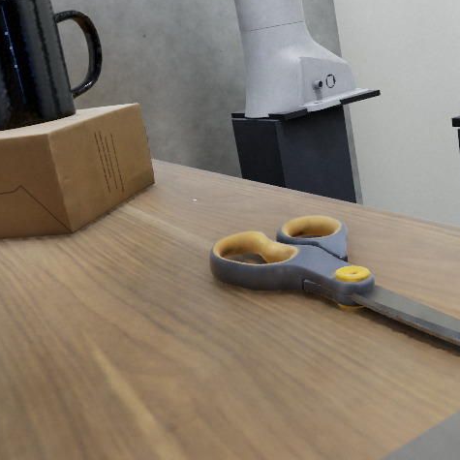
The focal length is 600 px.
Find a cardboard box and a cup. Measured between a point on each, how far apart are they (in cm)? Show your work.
Cardboard box: at (30, 185), depth: about 48.8 cm
Cup: at (6, 86), depth: about 51.3 cm
Offset across the image: about 8.9 cm
Depth offset = 51.3 - 48.8 = 2.5 cm
Straight-line distance = sqrt(offset across the image^2 + depth offset^2) = sqrt(8.9^2 + 2.5^2) = 9.2 cm
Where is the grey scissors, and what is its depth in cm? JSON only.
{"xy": [305, 262], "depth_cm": 30.7}
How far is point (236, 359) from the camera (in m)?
0.254
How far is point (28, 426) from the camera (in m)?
0.232
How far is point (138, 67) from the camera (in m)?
1.415
